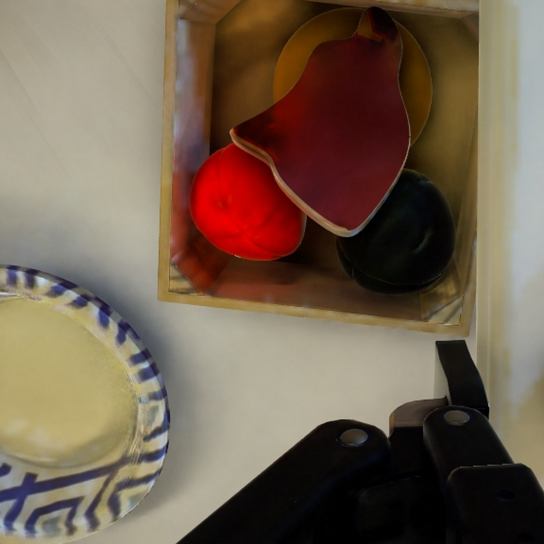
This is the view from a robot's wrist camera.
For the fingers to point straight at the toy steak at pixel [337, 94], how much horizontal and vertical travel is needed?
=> 0.047 m to the left, 0.059 m up
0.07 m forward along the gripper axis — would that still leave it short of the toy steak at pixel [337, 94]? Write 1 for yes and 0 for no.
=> 1
